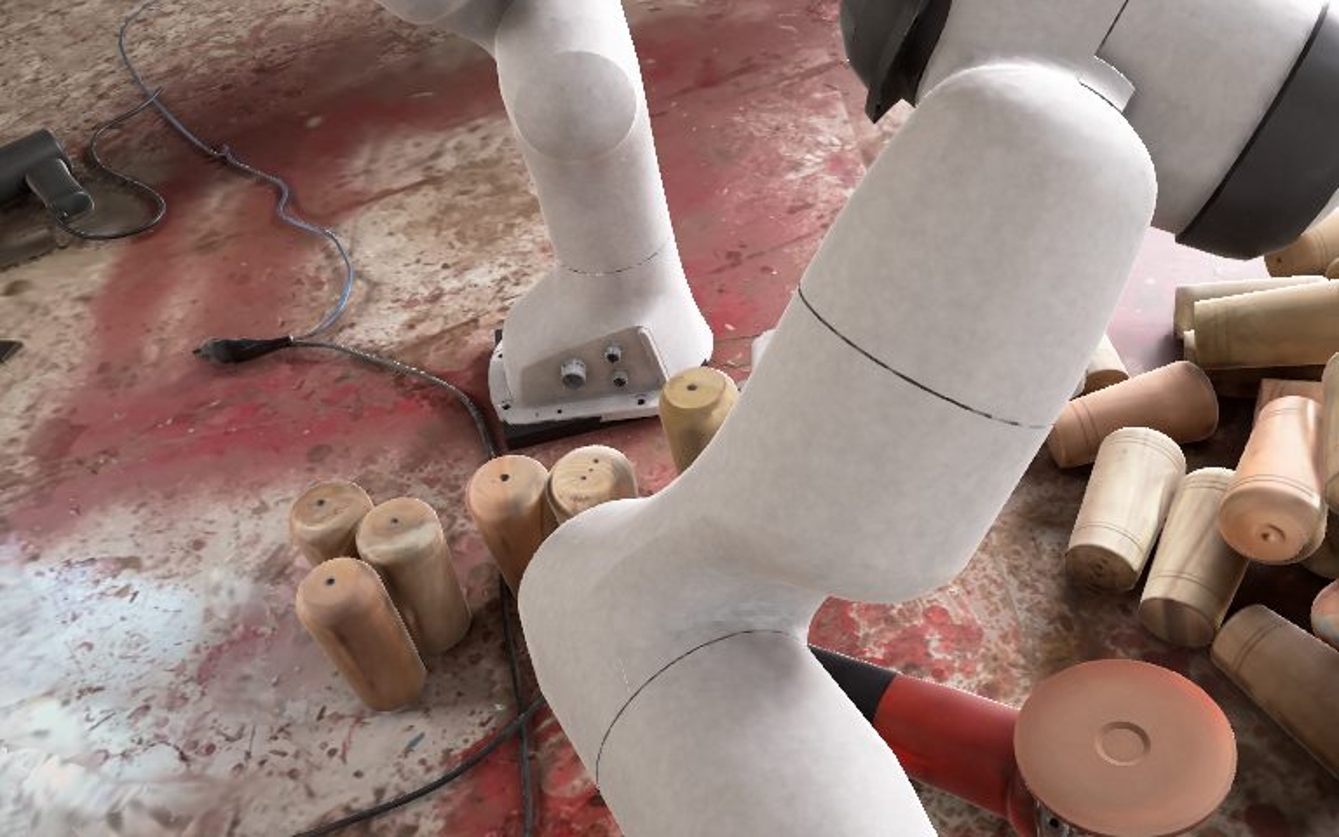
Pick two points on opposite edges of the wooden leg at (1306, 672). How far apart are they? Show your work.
Actual size ~ 6.1 cm
Edges: (1268, 714), (1331, 647)
Size in pixels = sqrt((1331 - 1268)**2 + (714 - 647)**2) = 92 px
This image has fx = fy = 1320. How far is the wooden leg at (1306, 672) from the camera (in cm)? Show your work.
Depth = focal length * actual size / size in pixels = 1320 * 6.1 / 92 = 87.5 cm
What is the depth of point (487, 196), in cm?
159.6
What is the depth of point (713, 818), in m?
0.492
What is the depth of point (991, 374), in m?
0.452
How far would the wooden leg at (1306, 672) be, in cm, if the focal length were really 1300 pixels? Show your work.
Depth = focal length * actual size / size in pixels = 1300 * 6.1 / 92 = 86.2 cm
